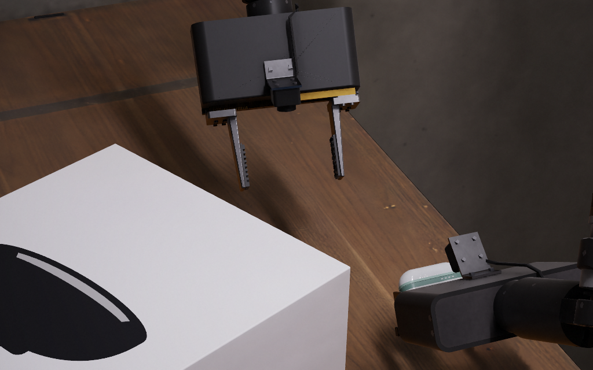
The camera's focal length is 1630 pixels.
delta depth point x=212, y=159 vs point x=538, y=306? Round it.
about 0.5 meters

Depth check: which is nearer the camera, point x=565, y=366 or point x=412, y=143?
point x=565, y=366

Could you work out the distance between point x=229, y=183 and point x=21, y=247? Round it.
about 0.5 meters

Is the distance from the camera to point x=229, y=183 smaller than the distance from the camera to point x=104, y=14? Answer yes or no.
yes

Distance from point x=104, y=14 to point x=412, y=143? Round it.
about 0.5 meters

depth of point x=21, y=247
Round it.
about 1.2 meters

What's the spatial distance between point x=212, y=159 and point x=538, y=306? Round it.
about 0.6 meters

